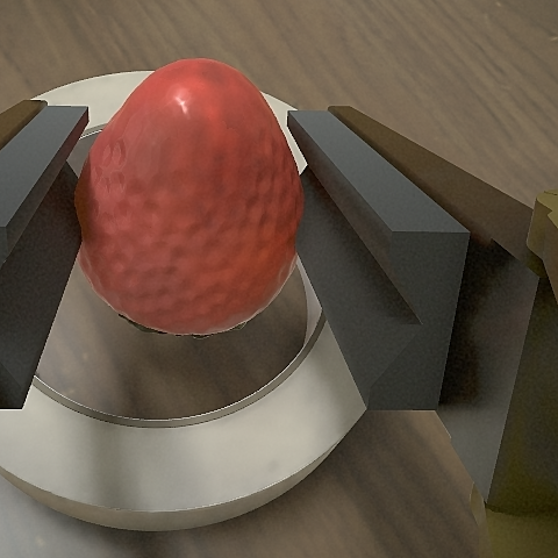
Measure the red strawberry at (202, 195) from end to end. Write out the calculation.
True size ≈ 4.2 cm
Endpoints: (101, 297), (277, 121)
Size in pixels = √((277 − 101)² + (297 − 121)²) = 249 px
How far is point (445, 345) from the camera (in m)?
0.071
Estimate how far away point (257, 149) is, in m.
0.101
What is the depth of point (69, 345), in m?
0.175
